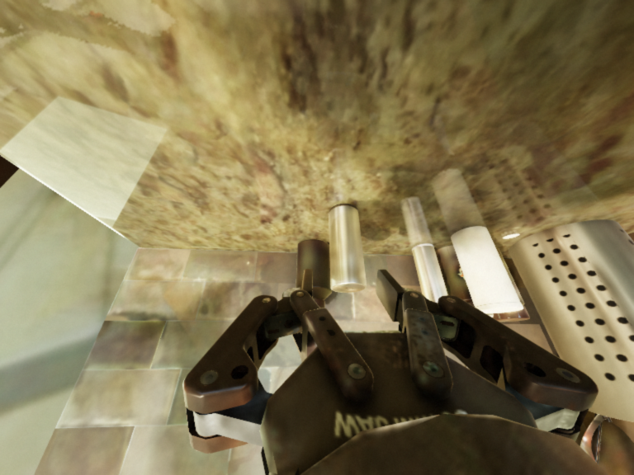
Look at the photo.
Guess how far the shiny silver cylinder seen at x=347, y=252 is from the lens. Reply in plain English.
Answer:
177 mm.
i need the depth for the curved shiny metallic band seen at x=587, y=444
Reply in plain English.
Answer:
Close to 199 mm.
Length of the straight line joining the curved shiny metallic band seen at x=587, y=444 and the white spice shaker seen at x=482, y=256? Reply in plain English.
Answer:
I get 198 mm.
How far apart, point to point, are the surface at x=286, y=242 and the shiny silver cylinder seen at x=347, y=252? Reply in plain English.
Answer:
Best guess: 120 mm.
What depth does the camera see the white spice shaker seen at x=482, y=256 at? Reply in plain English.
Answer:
About 223 mm.
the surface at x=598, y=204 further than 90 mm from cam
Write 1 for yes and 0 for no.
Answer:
1
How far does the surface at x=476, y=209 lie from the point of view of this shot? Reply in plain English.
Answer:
It's 212 mm away.
